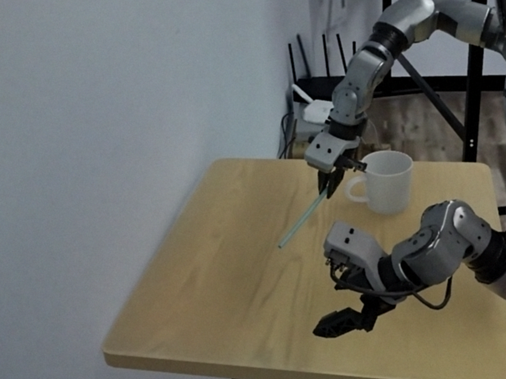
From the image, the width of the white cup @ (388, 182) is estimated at 11.3 cm.
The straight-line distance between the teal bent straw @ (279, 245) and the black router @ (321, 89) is 162.1 cm.
